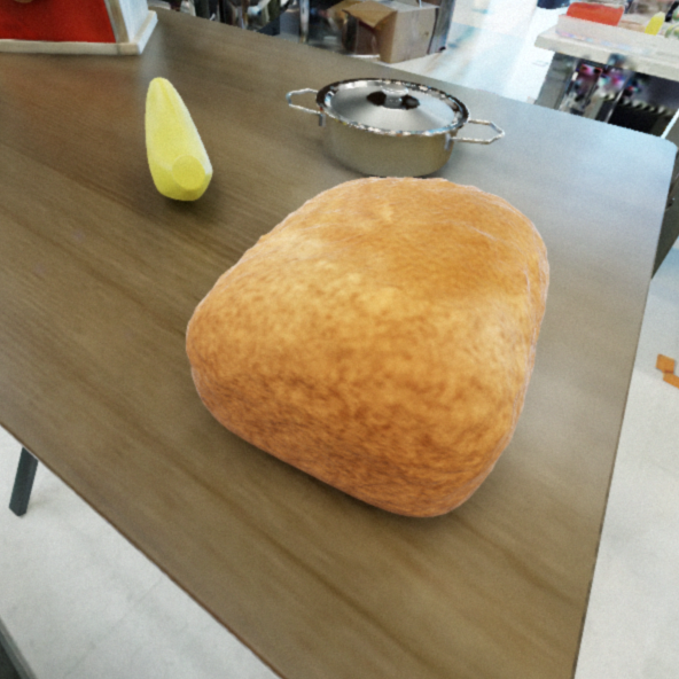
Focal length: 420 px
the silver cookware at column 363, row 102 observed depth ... 263 mm
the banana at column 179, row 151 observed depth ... 204 mm
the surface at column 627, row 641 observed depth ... 709 mm
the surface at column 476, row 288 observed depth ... 94 mm
